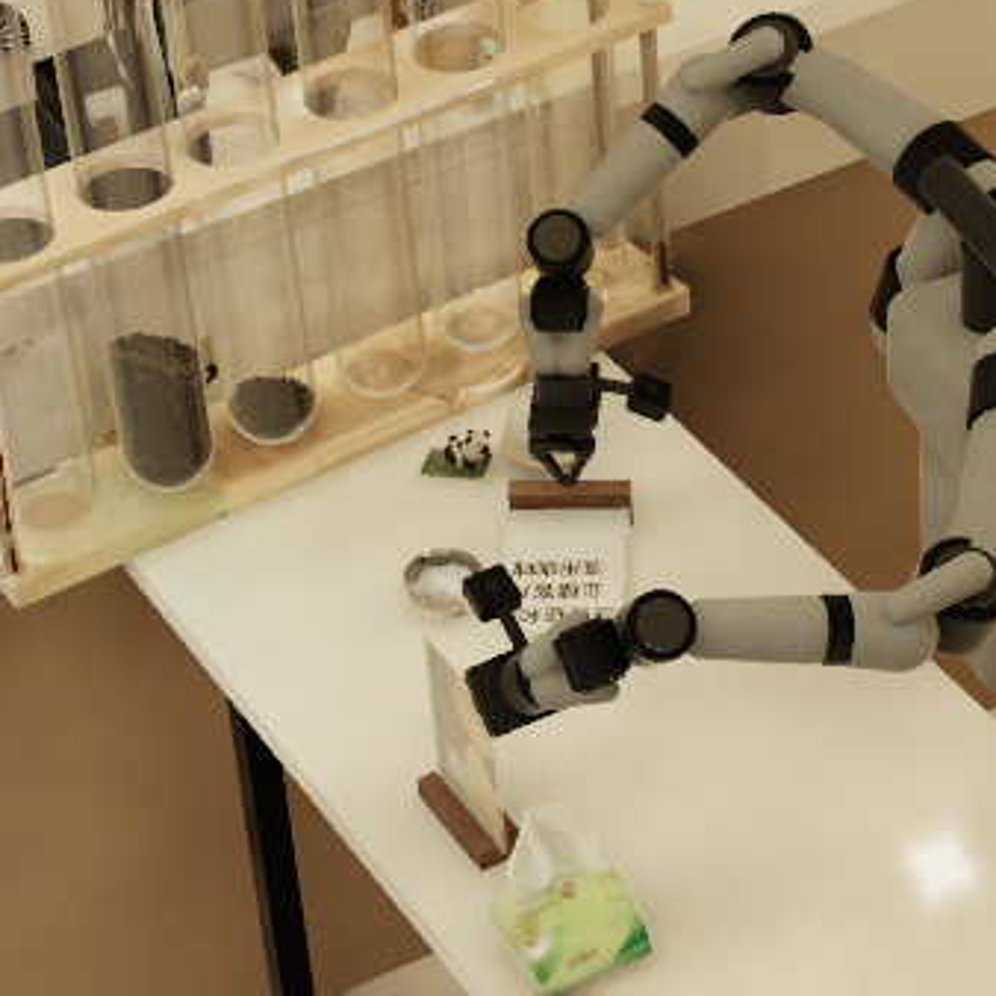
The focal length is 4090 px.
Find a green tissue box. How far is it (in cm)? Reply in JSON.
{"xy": [570, 912], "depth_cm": 374.5}
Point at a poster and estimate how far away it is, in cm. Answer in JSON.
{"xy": [461, 758], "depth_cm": 390.5}
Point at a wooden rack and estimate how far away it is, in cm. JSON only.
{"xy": [207, 163], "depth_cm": 418.0}
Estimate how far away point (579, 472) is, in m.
4.20
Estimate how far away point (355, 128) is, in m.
4.21
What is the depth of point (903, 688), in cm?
406.0
